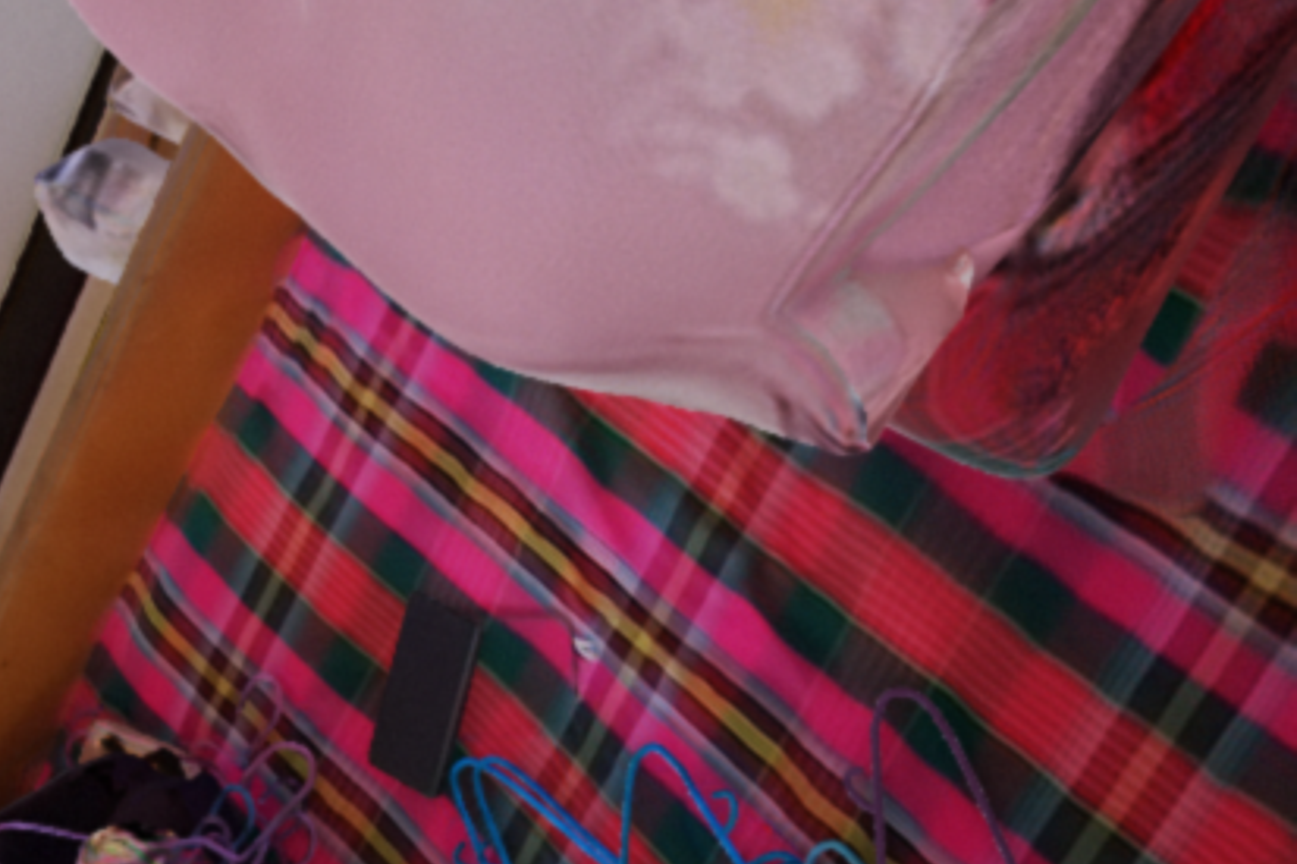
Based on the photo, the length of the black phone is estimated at 15 centimeters.
